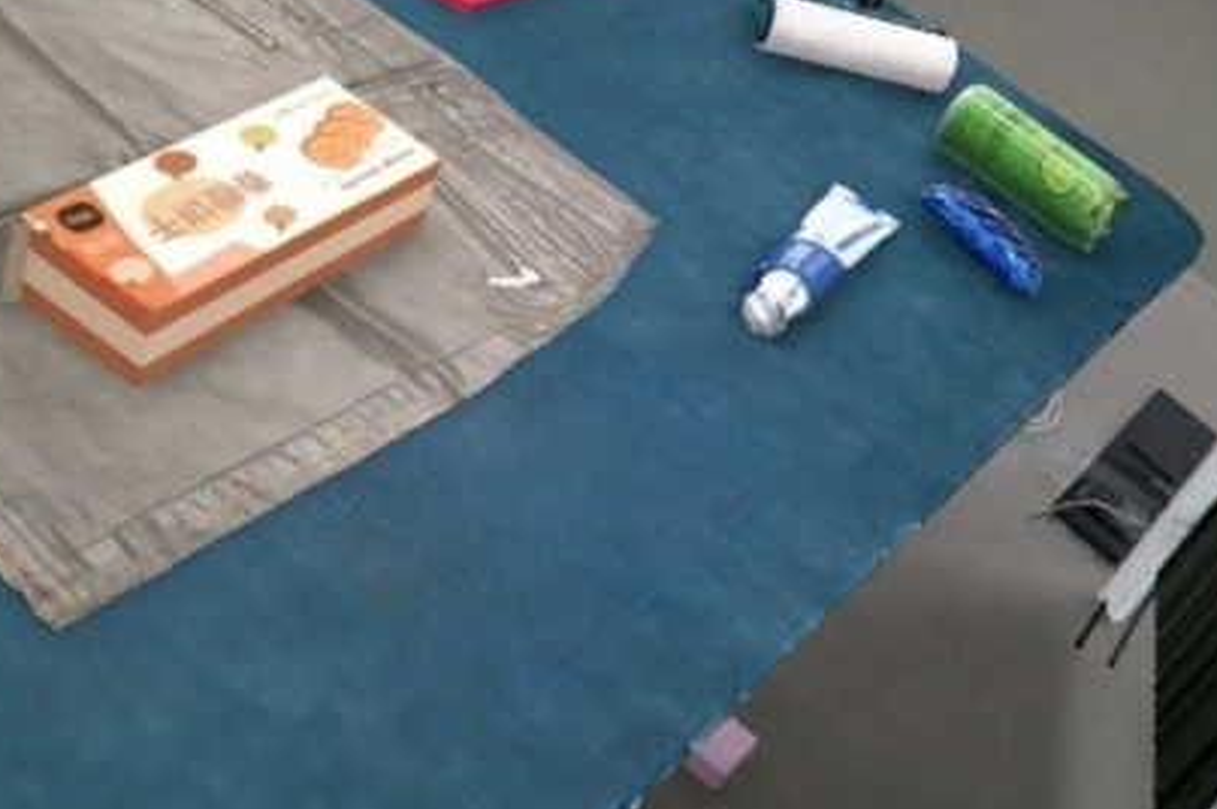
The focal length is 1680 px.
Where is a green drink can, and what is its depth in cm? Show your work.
Location: (1037, 179)
Opposite edges: (948, 105), (1112, 226)
Size in pixels = sqrt((1112 - 948)**2 + (226 - 105)**2) = 204 px
Real size ~ 15.5 cm
Depth = focal length * real size / size in pixels = 1680 * 15.5 / 204 = 127.6 cm
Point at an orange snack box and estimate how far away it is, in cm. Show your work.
Location: (212, 230)
Opposite edges: (172, 145), (268, 313)
Size in pixels = sqrt((268 - 172)**2 + (313 - 145)**2) = 193 px
Real size ~ 10.2 cm
Depth = focal length * real size / size in pixels = 1680 * 10.2 / 193 = 88.8 cm
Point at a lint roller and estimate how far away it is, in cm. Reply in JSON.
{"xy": [789, 19], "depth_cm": 129.2}
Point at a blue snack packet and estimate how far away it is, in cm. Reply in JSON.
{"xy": [955, 218], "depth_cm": 120.5}
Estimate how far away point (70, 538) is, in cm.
74.8
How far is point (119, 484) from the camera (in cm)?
77.9
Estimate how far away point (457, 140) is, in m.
1.074
